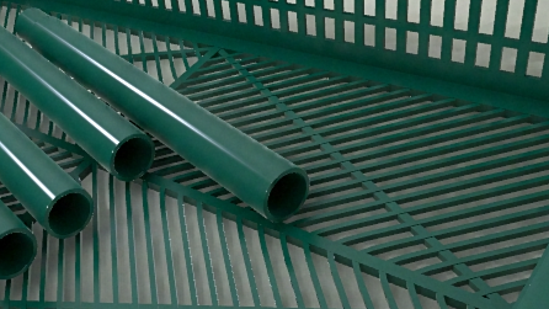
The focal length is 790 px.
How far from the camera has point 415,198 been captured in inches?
11.16

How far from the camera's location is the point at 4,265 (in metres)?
0.28

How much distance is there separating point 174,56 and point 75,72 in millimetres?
52

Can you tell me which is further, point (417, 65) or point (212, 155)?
point (417, 65)

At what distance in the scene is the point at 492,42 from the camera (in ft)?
1.01

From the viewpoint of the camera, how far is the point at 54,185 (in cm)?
28.0

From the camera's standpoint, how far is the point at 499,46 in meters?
0.31

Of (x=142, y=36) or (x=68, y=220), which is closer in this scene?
(x=68, y=220)

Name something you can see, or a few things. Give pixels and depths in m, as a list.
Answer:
- green pole [56,211]: 0.297 m

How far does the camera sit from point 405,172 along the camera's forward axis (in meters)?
0.29

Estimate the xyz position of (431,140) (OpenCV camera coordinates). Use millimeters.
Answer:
(56, -5, 304)

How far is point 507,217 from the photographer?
0.884ft

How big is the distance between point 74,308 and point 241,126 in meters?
0.11

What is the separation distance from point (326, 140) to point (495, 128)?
0.06m

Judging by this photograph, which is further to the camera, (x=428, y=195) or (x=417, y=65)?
(x=417, y=65)

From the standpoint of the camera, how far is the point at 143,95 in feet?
1.04

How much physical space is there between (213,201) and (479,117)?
103mm

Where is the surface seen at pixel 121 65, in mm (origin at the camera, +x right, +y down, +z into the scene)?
(-66, -38, 337)
